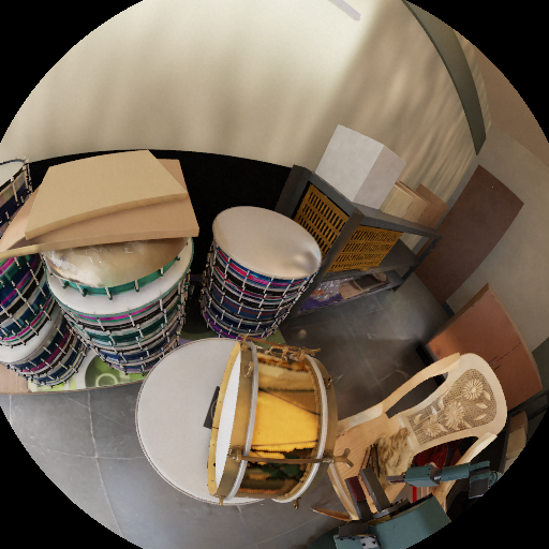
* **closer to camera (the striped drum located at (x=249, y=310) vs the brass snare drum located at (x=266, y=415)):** The brass snare drum.
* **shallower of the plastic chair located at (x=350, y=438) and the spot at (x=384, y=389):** The plastic chair located at (x=350, y=438).
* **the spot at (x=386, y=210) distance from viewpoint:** 978 mm.
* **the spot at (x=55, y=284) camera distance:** 335 mm.
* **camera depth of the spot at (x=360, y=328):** 1564 mm.
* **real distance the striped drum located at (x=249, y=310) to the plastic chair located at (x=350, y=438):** 647 mm.
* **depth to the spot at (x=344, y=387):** 1138 mm.
